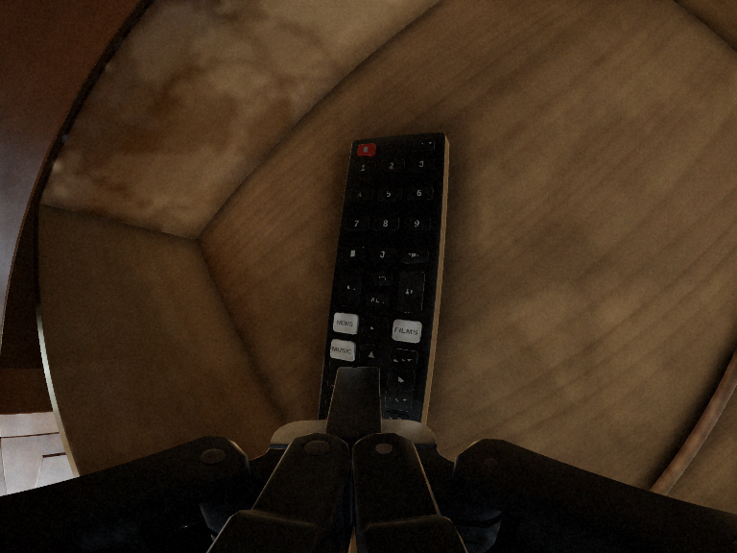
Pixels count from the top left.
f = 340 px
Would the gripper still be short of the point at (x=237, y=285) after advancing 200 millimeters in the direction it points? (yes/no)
No.

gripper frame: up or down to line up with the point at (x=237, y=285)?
Up.

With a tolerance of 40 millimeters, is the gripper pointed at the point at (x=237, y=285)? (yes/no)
No.

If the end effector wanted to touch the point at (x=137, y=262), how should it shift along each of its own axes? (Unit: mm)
116 millimeters to the left / 37 millimeters up / 54 millimeters forward.

